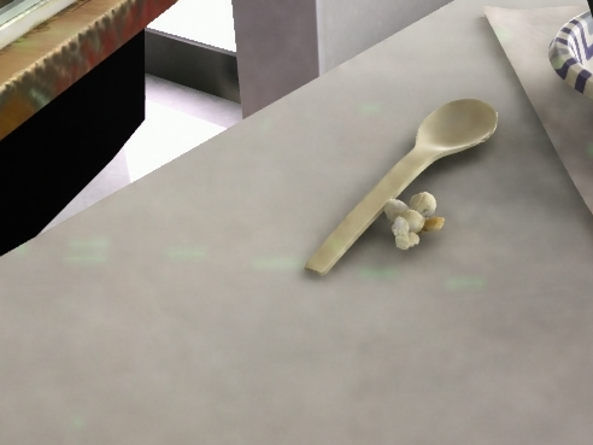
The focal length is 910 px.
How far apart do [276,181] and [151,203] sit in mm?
60

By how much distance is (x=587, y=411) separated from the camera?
296mm

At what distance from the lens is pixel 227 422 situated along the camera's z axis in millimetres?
302

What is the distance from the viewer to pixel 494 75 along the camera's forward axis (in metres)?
0.51

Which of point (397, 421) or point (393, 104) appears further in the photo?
point (393, 104)

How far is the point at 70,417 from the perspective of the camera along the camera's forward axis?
309mm

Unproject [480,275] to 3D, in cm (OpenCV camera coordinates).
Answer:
(7.2, 2.1, 36.0)

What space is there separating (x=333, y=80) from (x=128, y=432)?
278mm

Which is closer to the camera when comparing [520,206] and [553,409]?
[553,409]

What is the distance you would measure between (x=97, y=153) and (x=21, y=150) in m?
0.10

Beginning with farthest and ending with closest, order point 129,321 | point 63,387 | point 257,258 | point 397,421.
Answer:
point 257,258 → point 129,321 → point 63,387 → point 397,421

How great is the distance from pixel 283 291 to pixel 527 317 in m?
0.09

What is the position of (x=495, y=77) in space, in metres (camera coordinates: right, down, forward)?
(0.111, -0.080, 0.509)

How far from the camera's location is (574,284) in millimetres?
351

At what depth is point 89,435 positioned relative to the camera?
30.1 cm

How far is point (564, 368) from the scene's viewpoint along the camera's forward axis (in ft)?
1.03

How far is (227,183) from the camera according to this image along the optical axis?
432 millimetres

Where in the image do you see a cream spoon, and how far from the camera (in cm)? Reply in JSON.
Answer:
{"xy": [442, 129], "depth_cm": 45.5}
